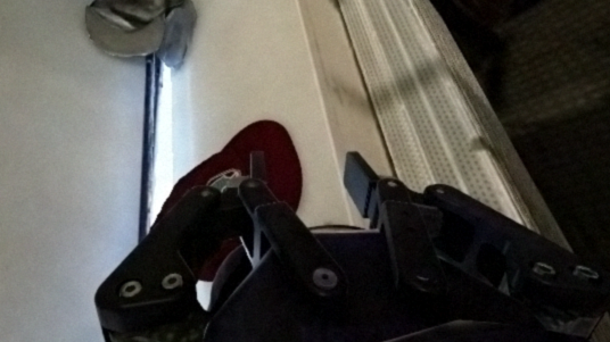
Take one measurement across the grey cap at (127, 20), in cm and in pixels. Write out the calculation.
True size ≈ 23.5 cm
Edges: (87, 33), (180, 4)
Size in pixels = √((180 - 87)² + (33 - 4)²) = 97 px
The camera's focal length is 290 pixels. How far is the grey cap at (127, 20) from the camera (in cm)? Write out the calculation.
Distance from the camera = focal length × true size / size in pixels = 290 × 23.5 / 97 = 70.3 cm
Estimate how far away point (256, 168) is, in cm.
14.2
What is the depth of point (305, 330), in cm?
6.3
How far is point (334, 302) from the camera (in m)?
0.067
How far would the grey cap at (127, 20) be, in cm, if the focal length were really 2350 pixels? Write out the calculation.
Distance from the camera = focal length × true size / size in pixels = 2350 × 23.5 / 97 = 569.3 cm
